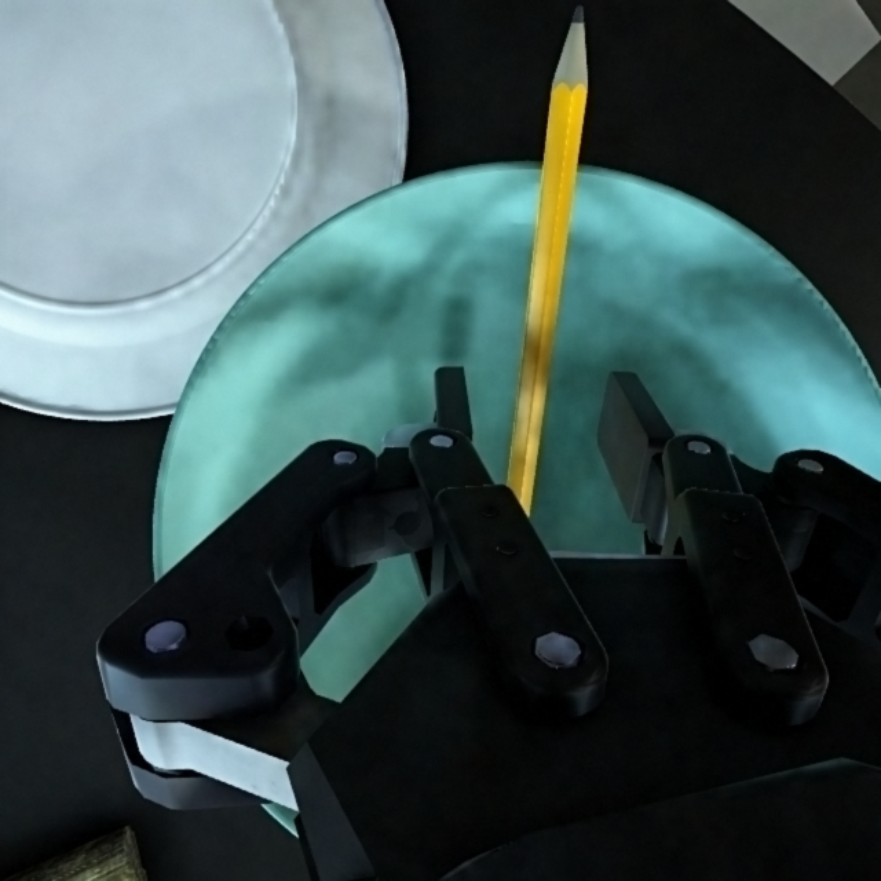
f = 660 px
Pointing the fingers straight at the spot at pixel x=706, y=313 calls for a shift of 5 cm right and 2 cm up.
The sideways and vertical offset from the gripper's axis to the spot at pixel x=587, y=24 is 3 cm right and 9 cm up.
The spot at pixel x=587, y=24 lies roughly 14 cm from the fingertips.
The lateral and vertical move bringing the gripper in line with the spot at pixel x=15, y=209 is 15 cm left and 4 cm up.
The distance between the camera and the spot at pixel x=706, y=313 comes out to 18 cm.
